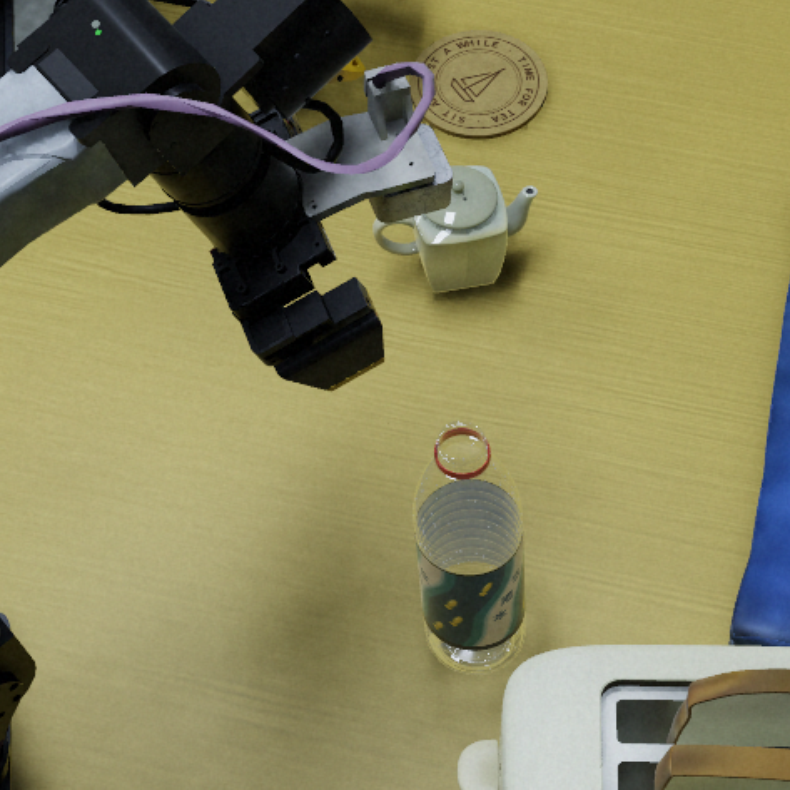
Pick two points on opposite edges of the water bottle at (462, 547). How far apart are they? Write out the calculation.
True size: about 6.1 cm
Opposite edges: (416, 550), (522, 545)
Apparent size = sqrt((522 - 416)^2 + (550 - 545)^2) = 106 px
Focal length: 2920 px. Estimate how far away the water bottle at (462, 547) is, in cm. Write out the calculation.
Depth = focal length * true size / apparent size = 2920 * 6.1 / 106 = 168.0 cm
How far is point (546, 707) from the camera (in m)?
1.570
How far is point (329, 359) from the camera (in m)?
1.513
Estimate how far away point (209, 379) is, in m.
1.896
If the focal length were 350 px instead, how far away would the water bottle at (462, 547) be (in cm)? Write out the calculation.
Depth = focal length * true size / apparent size = 350 * 6.1 / 106 = 20.1 cm
